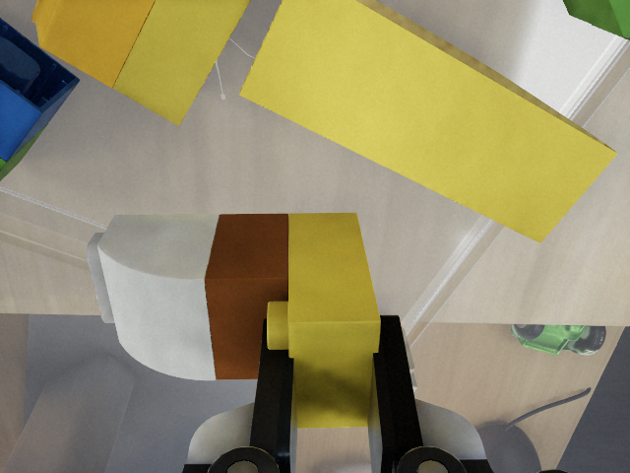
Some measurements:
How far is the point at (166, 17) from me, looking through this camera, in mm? About 133 mm.
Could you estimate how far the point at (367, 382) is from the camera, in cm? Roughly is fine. About 12 cm.
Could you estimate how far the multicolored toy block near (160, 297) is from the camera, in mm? About 128 mm.
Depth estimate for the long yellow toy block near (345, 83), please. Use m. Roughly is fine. About 0.13 m.
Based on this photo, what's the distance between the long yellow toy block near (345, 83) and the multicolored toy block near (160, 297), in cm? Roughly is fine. About 7 cm.
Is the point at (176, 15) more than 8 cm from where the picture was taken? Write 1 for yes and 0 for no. 1
